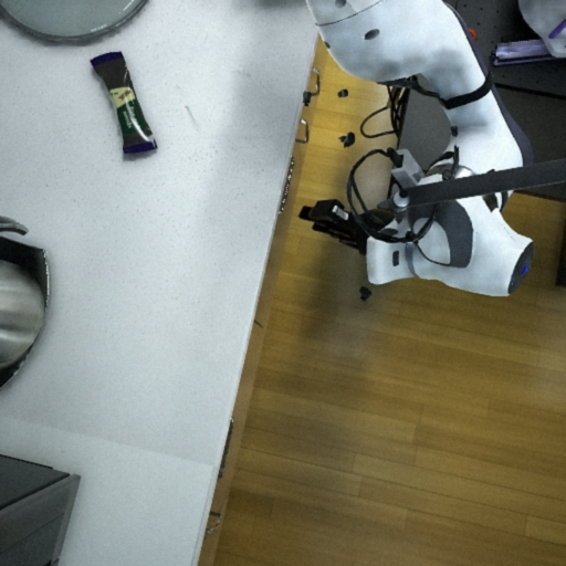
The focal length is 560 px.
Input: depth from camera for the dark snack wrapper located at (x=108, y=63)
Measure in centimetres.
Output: 82.6 cm
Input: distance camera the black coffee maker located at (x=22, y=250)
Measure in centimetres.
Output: 79.3 cm
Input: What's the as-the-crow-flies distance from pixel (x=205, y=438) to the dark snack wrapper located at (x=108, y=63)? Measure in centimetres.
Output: 55.5 cm
